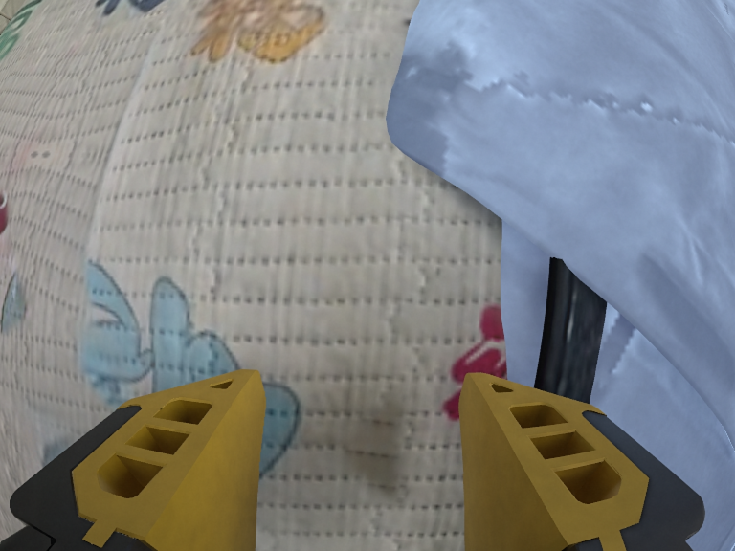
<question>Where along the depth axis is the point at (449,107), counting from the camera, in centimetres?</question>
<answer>10.3</answer>
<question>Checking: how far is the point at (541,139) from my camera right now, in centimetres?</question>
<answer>10.0</answer>
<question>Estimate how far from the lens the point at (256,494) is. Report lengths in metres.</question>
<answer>0.079</answer>
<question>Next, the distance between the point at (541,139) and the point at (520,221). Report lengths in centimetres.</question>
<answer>2.9</answer>
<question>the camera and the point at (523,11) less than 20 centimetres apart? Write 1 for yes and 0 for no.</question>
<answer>1</answer>
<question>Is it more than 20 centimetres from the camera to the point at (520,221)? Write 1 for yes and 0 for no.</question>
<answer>0</answer>
